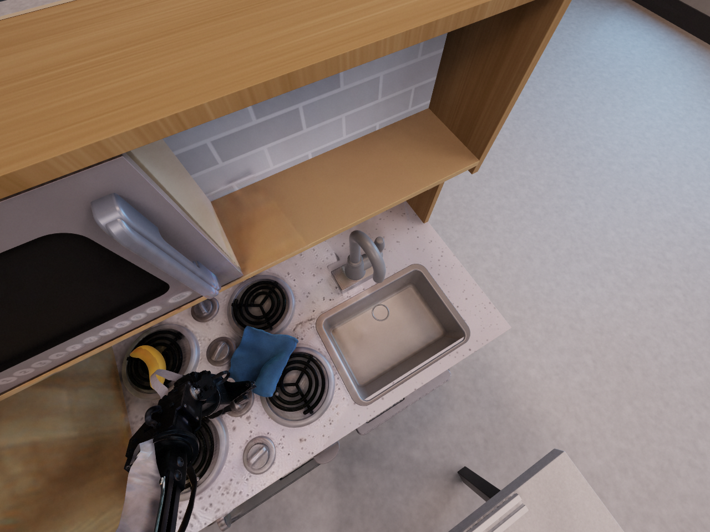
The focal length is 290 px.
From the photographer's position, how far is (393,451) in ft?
3.275

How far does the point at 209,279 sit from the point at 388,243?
0.418 metres

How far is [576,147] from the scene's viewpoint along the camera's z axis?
154.7cm

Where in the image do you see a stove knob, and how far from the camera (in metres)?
(260, 453), 0.466 metres

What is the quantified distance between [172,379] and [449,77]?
54.8 cm

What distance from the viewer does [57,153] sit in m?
0.154

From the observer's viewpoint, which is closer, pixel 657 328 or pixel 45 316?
pixel 45 316

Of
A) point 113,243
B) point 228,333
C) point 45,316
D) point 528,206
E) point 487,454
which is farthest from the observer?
point 528,206

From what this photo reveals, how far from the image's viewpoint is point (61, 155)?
0.509 feet

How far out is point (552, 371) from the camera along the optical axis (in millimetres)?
1100

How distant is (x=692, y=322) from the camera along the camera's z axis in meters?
1.171

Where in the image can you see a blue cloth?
(248,362)

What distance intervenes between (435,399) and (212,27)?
1.153 metres

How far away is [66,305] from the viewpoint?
0.837ft

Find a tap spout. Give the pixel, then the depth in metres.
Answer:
(379,264), 0.424 metres

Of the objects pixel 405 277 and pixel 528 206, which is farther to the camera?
pixel 528 206

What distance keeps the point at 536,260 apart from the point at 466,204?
400 mm

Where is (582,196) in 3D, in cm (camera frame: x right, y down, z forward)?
(111.2, -34.1, 142.0)

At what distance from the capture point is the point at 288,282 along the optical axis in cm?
60.4

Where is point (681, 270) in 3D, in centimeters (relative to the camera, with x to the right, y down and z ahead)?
(142.3, 1.8, 126.1)
